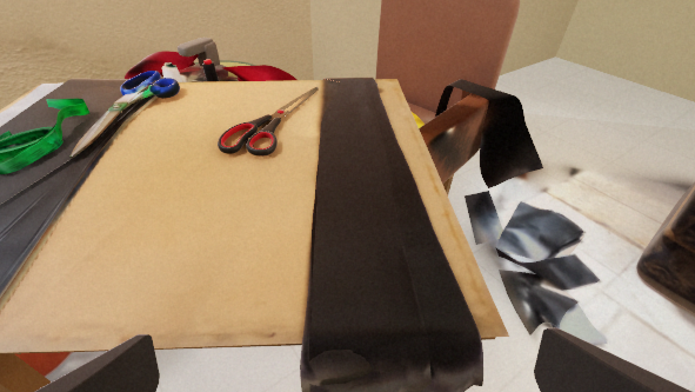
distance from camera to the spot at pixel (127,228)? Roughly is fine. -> I'd estimate 35 centimetres.
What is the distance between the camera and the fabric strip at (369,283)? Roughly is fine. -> Roughly 31 centimetres from the viewpoint.
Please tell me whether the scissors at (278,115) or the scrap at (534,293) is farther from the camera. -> Probably the scrap.
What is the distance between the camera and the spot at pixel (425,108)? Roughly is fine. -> About 138 centimetres.
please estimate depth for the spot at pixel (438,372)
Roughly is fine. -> It's roughly 28 centimetres from the lens.
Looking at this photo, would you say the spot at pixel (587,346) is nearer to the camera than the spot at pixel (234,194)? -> yes
